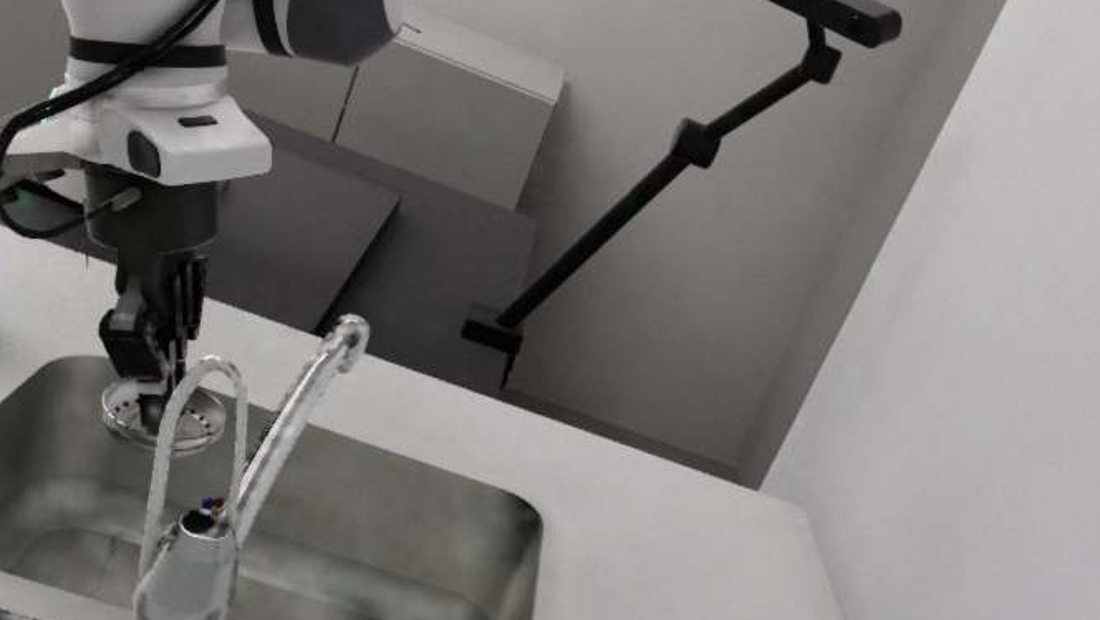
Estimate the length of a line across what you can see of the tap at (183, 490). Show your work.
Real span ≈ 4.0 cm
Endpoints: (151, 485), (238, 499)
Span in pixels = sqrt((238 - 151)^2 + (499 - 485)^2) = 88 px
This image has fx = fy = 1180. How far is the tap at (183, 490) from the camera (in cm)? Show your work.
Depth = focal length * real span / span in pixels = 1180 * 4.0 / 88 = 53.6 cm
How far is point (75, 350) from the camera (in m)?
0.867
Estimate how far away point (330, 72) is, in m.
2.403
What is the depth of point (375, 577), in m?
0.945
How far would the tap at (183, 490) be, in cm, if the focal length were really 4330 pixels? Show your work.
Depth = focal length * real span / span in pixels = 4330 * 4.0 / 88 = 196.8 cm
